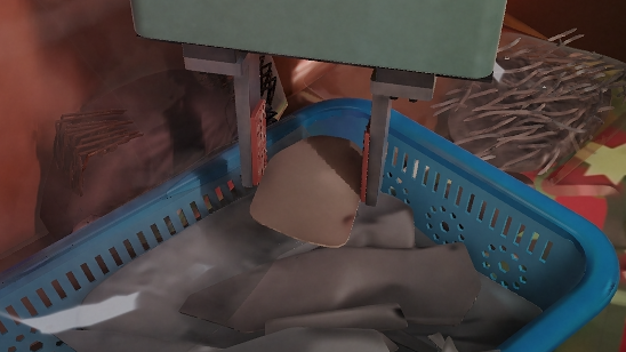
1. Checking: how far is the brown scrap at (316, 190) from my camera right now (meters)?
approximately 0.404 m
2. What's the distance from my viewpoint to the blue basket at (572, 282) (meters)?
approximately 0.380 m
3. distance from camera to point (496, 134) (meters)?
approximately 0.509 m
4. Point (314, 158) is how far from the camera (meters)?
approximately 0.423 m
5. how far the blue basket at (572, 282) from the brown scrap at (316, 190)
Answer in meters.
approximately 0.124 m
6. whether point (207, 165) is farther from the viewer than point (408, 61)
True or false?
true
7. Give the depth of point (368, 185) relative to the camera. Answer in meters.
approximately 0.392 m
